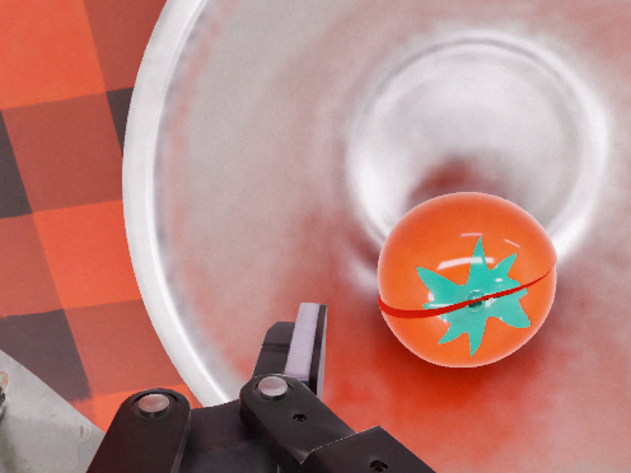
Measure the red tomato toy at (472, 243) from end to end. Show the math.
Real size ~ 5.4 cm
Endpoints: (377, 266), (541, 227)
Size in the image = sqrt((541 - 377)**2 + (266 - 227)**2) = 169 px
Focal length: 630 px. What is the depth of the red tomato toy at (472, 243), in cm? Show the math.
Distance from the camera = focal length * real size / size in the image = 630 * 5.4 / 169 = 20.1 cm
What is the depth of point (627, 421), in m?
0.195
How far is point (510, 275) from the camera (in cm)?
19.1
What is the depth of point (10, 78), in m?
0.231
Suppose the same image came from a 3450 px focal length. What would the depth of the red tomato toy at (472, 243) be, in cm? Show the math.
Distance from the camera = focal length * real size / size in the image = 3450 * 5.4 / 169 = 110.2 cm
